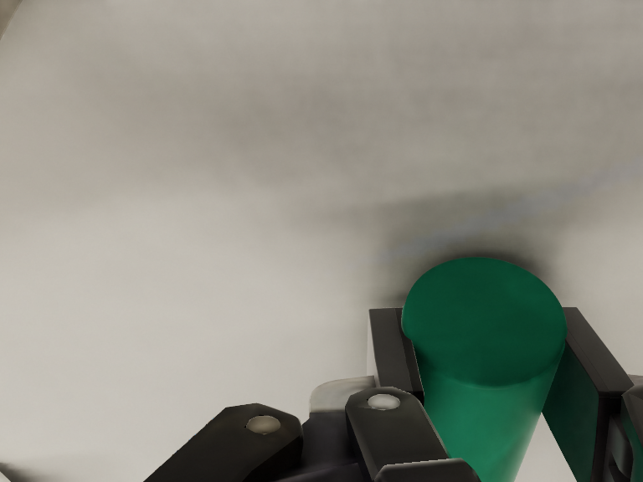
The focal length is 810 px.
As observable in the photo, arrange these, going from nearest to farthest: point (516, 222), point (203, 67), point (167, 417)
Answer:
point (203, 67) → point (516, 222) → point (167, 417)

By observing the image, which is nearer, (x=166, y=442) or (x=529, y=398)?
(x=529, y=398)

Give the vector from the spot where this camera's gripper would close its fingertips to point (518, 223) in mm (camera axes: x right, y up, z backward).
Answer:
(9, 26, 5)

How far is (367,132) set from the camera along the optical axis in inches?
5.87

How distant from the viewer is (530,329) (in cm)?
15.2

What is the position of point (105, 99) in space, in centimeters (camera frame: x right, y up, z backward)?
(-3.8, 2.5, -14.3)

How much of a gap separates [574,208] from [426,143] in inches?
1.39

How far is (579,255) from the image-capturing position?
0.172 metres

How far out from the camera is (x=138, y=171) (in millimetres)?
154

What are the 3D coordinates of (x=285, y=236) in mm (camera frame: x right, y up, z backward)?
(-7, 1, -166)

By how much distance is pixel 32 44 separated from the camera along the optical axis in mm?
136

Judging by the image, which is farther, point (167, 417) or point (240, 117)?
point (167, 417)

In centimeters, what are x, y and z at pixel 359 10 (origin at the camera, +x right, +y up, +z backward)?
(0.6, 3.8, -13.3)

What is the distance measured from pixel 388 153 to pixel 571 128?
0.111 feet

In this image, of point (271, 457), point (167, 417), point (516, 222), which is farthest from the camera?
point (167, 417)

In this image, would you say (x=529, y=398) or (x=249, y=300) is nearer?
(x=529, y=398)

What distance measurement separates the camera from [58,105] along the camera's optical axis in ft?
0.472

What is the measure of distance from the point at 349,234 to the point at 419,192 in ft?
0.057

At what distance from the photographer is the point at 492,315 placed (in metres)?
0.154

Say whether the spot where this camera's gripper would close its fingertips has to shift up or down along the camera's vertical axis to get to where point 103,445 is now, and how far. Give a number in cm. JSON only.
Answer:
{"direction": "down", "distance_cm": 3.2}

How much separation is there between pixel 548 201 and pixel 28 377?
0.417ft

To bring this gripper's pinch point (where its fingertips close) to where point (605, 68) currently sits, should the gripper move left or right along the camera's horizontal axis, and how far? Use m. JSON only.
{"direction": "right", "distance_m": 0.019}

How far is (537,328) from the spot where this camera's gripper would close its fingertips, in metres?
0.021

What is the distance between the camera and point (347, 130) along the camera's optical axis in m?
0.149

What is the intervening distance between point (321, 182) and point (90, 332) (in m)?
0.068

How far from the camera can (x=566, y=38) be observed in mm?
137
